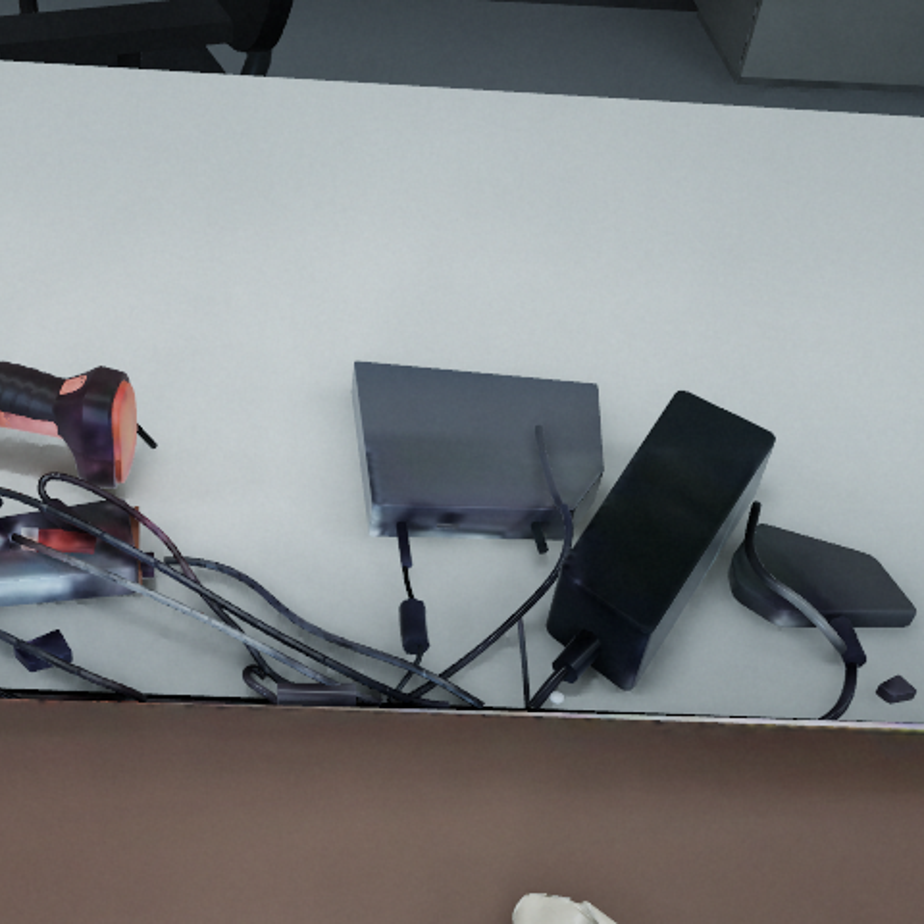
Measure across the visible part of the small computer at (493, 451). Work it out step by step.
Real size ≈ 15.9 cm
Opposite edges: (358, 448), (602, 454)
Size in the image = √((602 - 358)² + (454 - 448)²) = 244 px
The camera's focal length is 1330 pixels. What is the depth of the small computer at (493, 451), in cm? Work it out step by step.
Distance from the camera = focal length · real size / size in the image = 1330 · 15.9 / 244 = 86.7 cm
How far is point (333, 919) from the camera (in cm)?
62.4
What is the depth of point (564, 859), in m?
0.657
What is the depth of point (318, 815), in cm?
66.6
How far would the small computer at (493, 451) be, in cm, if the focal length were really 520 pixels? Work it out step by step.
Distance from the camera = focal length · real size / size in the image = 520 · 15.9 / 244 = 33.9 cm
